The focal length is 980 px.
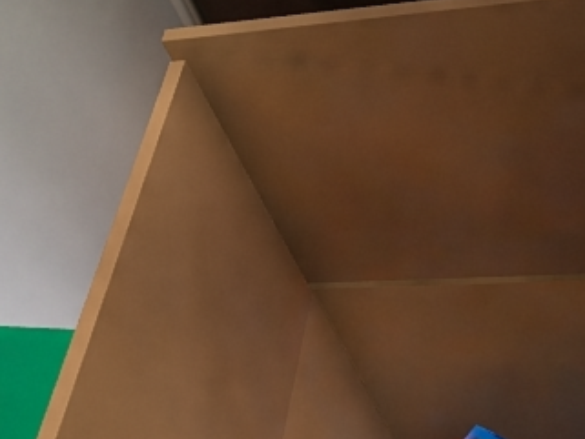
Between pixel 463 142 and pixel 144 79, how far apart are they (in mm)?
1139

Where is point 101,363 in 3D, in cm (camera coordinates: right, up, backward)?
(-2.3, -1.7, -11.8)

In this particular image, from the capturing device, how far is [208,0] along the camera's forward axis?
129.1 centimetres

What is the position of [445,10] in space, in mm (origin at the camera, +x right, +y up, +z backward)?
(20, 27, -127)

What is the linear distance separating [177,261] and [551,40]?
58 millimetres

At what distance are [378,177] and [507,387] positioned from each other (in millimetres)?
72

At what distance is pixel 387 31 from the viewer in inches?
5.19

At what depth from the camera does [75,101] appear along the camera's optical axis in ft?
3.701

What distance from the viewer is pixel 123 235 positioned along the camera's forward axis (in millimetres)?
125

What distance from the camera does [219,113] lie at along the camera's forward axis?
0.497ft

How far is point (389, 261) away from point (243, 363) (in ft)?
0.115

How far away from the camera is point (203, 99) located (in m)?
0.147

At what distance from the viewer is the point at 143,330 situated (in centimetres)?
12.7

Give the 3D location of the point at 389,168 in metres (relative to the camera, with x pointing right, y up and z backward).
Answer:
(0.015, 0.008, -0.154)

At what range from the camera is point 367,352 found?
203 mm

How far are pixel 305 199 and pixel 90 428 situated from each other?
0.204 feet

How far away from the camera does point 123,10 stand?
3.977 feet
